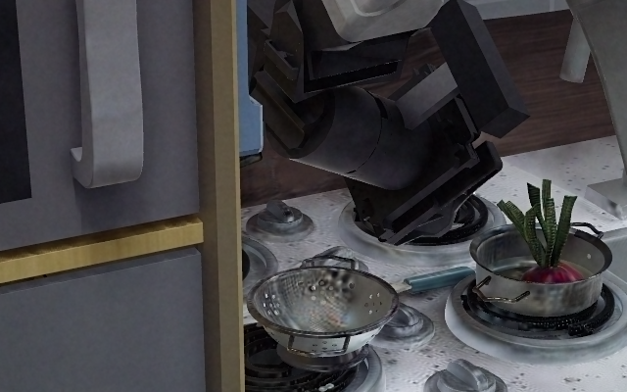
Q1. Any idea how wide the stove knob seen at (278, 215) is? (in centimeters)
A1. 3.5 centimeters

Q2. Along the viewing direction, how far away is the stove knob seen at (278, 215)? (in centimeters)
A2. 120.5 centimeters

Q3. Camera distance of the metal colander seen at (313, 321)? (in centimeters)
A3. 101.2 centimeters

